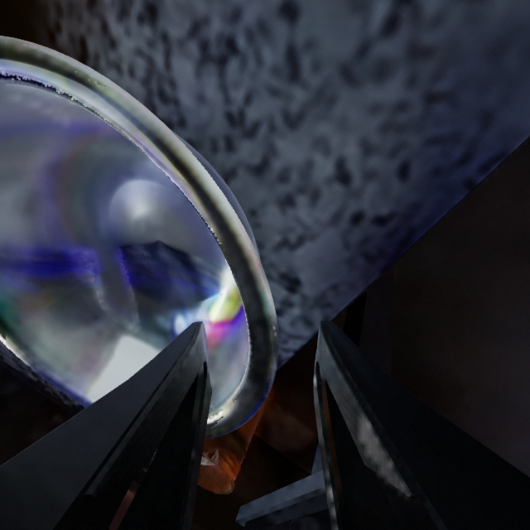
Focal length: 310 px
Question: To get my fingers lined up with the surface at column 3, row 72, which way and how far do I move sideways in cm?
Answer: 6 centimeters left

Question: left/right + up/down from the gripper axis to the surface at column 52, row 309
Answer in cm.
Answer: 10 centimeters left, then 3 centimeters down

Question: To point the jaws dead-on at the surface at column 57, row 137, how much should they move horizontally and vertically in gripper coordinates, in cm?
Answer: 8 centimeters left, then 5 centimeters up

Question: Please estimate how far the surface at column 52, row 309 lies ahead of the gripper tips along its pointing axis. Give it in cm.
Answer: 5 centimeters

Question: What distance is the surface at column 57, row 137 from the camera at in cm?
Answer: 12 centimeters

